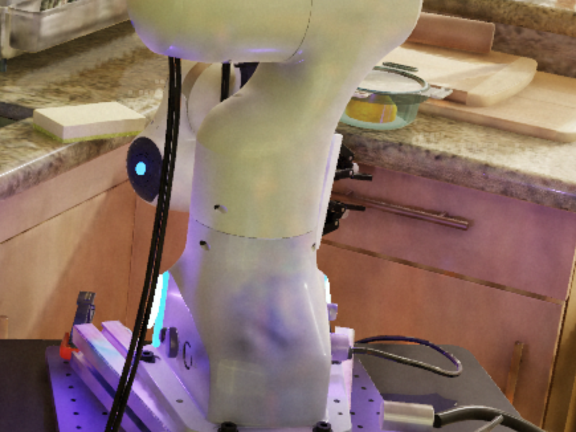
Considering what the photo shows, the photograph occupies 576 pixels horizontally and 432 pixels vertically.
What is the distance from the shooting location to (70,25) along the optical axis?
1.970 meters

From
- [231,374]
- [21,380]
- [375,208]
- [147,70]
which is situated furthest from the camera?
[147,70]

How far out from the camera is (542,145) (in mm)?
1896

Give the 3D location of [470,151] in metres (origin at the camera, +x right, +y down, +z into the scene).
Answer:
(0.226, -0.080, 1.830)

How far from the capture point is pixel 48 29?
1.912 meters

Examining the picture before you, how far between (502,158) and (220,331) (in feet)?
2.400

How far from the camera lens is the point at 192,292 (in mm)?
1220

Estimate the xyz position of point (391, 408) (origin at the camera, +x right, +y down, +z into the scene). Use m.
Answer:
(0.083, 0.156, 1.192)

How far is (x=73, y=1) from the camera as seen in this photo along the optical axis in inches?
77.19

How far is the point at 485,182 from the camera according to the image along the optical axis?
1792 mm

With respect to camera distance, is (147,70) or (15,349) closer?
(15,349)

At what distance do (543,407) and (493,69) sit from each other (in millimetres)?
512

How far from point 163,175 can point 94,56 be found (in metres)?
0.884

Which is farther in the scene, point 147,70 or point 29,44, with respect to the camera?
point 147,70

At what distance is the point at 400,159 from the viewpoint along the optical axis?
5.995 feet

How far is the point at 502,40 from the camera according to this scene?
2.257 m

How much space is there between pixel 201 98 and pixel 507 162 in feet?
1.426
